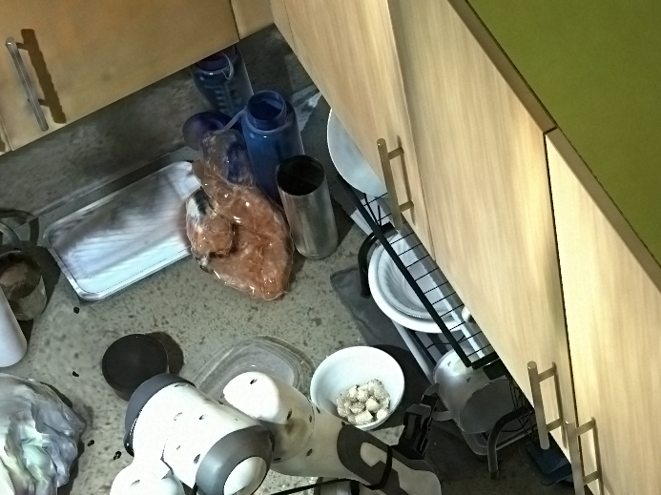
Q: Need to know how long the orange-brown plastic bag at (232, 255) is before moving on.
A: In the real world, the longest dimension of the orange-brown plastic bag at (232, 255) is about 0.8 feet.
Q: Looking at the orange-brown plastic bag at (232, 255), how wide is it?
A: The estimated width of the orange-brown plastic bag at (232, 255) is 0.5 feet.
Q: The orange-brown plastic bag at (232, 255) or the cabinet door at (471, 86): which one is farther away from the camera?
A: In this photo, of the orange-brown plastic bag at (232, 255) and the cabinet door at (471, 86), the more distant one is the orange-brown plastic bag.
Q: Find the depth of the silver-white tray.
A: From the lens, the silver-white tray is about 15.3 feet away.
